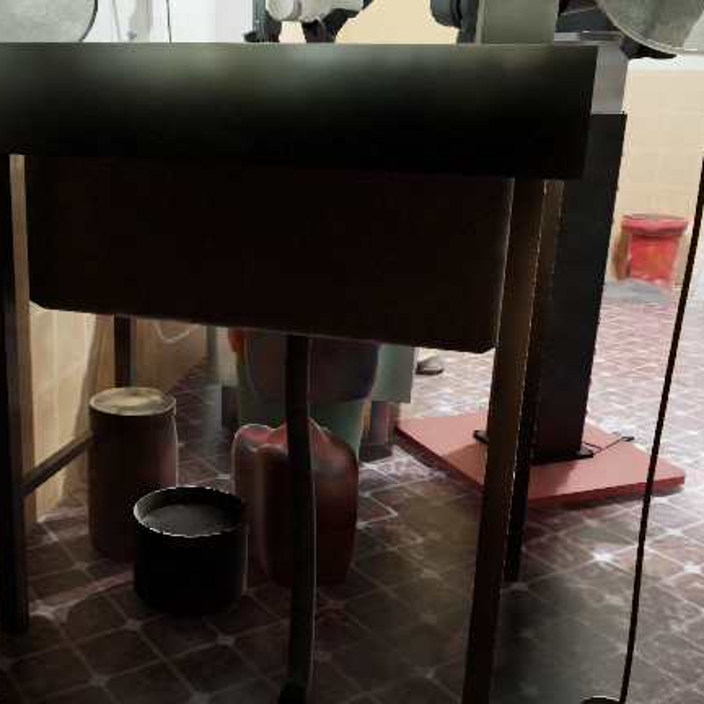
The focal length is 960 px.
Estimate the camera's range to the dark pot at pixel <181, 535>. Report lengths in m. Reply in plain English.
The camera sees the dark pot at pixel <181, 535> at a depth of 1.56 metres.

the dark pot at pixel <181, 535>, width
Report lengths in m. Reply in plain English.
For the dark pot at pixel <181, 535>, the width is 0.18 metres.

